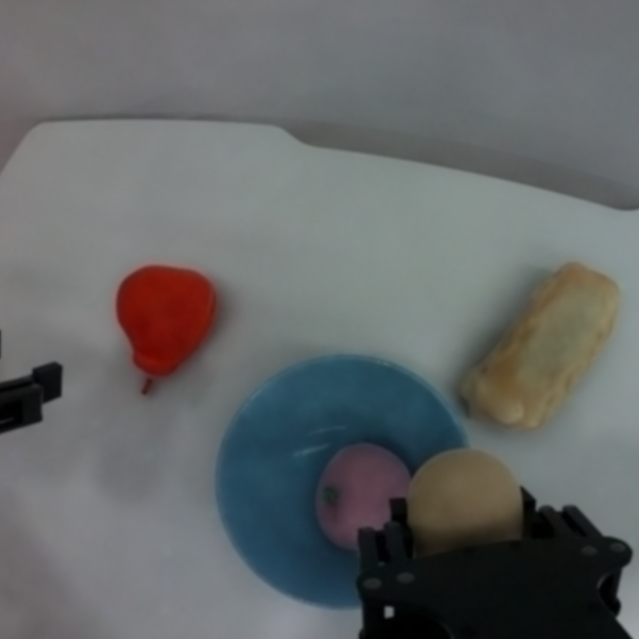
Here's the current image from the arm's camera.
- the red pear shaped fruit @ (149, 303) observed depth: 32.5 centimeters
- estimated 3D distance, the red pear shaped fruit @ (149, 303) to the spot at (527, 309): 27.5 centimeters
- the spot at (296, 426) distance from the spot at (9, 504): 29.7 centimeters
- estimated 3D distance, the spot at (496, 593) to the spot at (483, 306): 27.6 centimeters
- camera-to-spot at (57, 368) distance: 22.0 centimeters
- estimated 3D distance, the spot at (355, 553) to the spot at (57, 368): 21.9 centimeters
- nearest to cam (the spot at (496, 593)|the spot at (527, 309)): the spot at (496, 593)
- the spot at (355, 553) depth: 28.3 centimeters
